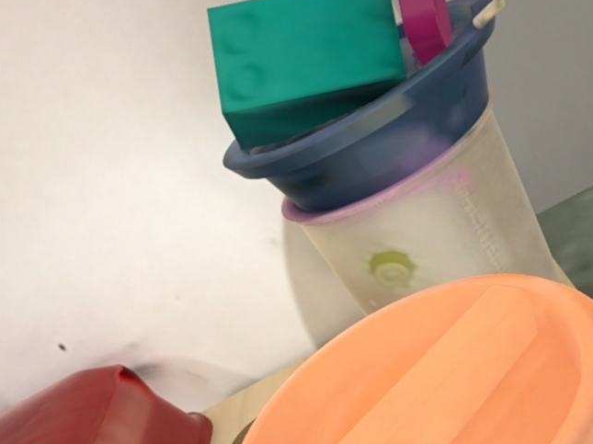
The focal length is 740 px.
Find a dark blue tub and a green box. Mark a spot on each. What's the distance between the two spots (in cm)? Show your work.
Dark blue tub: at (360, 165), depth: about 51.8 cm
Green box: at (312, 53), depth: about 51.6 cm
Difference across the image: about 8.5 cm
Depth difference = 51.8 - 51.6 = 0.2 cm
Total distance = sqrt(difference across the image^2 + depth difference^2) = sqrt(8.5^2 + 0.2^2) = 8.5 cm
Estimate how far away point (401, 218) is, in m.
0.544
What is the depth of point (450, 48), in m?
0.492
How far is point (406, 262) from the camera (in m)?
0.566
